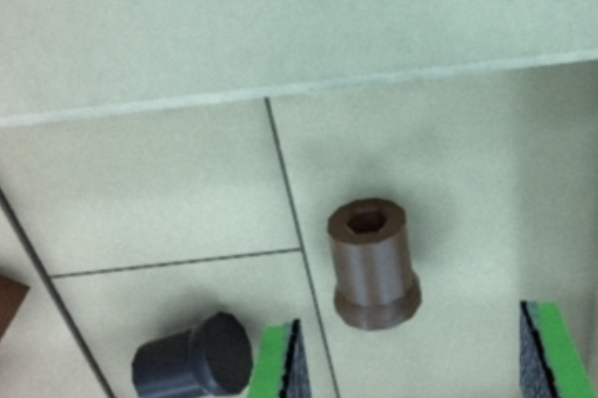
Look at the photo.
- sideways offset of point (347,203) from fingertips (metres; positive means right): -0.020
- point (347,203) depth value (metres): 0.247
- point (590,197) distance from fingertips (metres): 0.124
